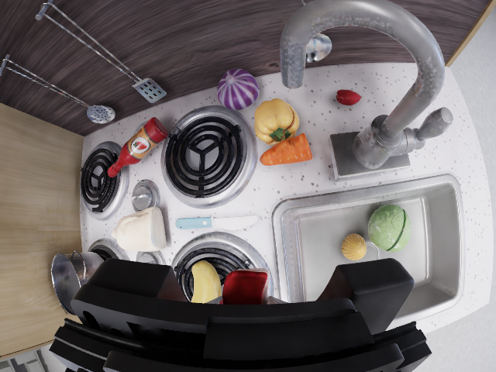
Is the yellow bell pepper seen at column 278, row 119 sitting left or right of the fingertips? Answer in a sentence. Answer: Aligning the TCP with the yellow bell pepper seen at column 278, row 119 requires a shift to the right.
in gripper-cam coordinates, is the yellow bell pepper seen at column 278, row 119 an up move or a down move? Answer in a sentence. Answer: In my own camera frame, to point at the yellow bell pepper seen at column 278, row 119 I have to go up.
The green cabbage seen at column 381, row 225: left or right of the hand? Answer in a sentence. Answer: With respect to the fingers, the green cabbage seen at column 381, row 225 is located on the right.
Need the left-right offset of the tap spout wrt the fingertips. Answer in a sentence. Answer: The left/right gap between the gripper fingers and the tap spout measures 0.027 metres right.
How far to the side of the end effector does the purple striped onion lie? Answer in a sentence. Answer: To be in line with the purple striped onion, the fingertips should slide 0.004 metres left.
gripper pushed 0.21 metres where it points... still short of the light blue handled knife? Reply YES or NO. Answer: NO
Relative to my gripper, is the light blue handled knife on the left or the right? Answer in a sentence. Answer: Compared with the jaws, the light blue handled knife is off to the left.
Forward gap along the tool axis between gripper tips and the yellow bell pepper seen at column 278, row 119? Answer in a sentence. Answer: Ignoring sideways offset, the yellow bell pepper seen at column 278, row 119 is ahead of the fingertips along the gripper's pointing direction by 0.116 metres.
